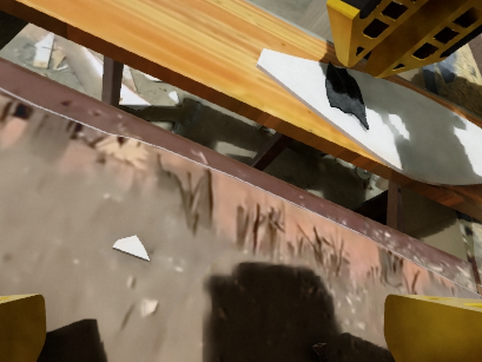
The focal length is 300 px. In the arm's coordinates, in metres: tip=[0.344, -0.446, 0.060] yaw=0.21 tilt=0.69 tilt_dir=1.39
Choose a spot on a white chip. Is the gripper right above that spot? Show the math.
White chip: pixel (138, 249)
Where the gripper would land: (179, 320)
Gap right in the picture ≈ -0.019 m
Gap up in the picture ≈ 0.026 m
Picture right, in the arm's axes = (cos(yaw), sin(yaw)) = (cos(0.21), sin(0.21)) = (0.978, 0.208)
Picture up, in the arm's axes = (-sin(yaw), cos(yaw)) = (-0.208, 0.978)
Move = gap right * picture right + gap up * picture up = -0.019 * (0.978, 0.208) + 0.026 * (-0.208, 0.978) = (-0.024, 0.021) m
Goal = tip + move = (0.344, -0.446) + (-0.024, 0.021) = (0.320, -0.425) m
Length of the move = sqrt((-0.024)^2 + 0.021^2) = 0.032 m
Lined up (within 0.02 m)? 0.032 >= 0.02, so no
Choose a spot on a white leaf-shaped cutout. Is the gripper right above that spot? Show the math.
White leaf-shaped cutout: pixel (391, 111)
Where the gripper would land: (179, 320)
Gap right in the picture ≈ 0.148 m
Gap up in the picture ≈ 0.134 m
Picture right, in the arm's axes = (cos(yaw), sin(yaw)) = (cos(0.21), sin(0.21)) = (0.978, 0.208)
Picture up, in the arm's axes = (-sin(yaw), cos(yaw)) = (-0.208, 0.978)
Move = gap right * picture right + gap up * picture up = 0.148 * (0.978, 0.208) + 0.134 * (-0.208, 0.978) = (0.117, 0.162) m
Goal = tip + move = (0.344, -0.446) + (0.117, 0.162) = (0.461, -0.284) m
Length of the move = sqrt(0.117^2 + 0.162^2) = 0.200 m
Lined up (within 0.02 m)? 0.200 >= 0.02, so no
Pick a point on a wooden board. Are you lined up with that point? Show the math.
Wooden board: pixel (134, 14)
Where the gripper would land: (179, 320)
Gap right in the picture ≈ -0.037 m
Gap up in the picture ≈ 0.159 m
Picture right, in the arm's axes = (cos(yaw), sin(yaw)) = (cos(0.21), sin(0.21)) = (0.978, 0.208)
Picture up, in the arm's axes = (-sin(yaw), cos(yaw)) = (-0.208, 0.978)
Move = gap right * picture right + gap up * picture up = -0.037 * (0.978, 0.208) + 0.159 * (-0.208, 0.978) = (-0.069, 0.148) m
Goal = tip + move = (0.344, -0.446) + (-0.069, 0.148) = (0.275, -0.298) m
Length of the move = sqrt((-0.069)^2 + 0.148^2) = 0.163 m
Lined up (within 0.02 m)? 0.163 >= 0.02, so no
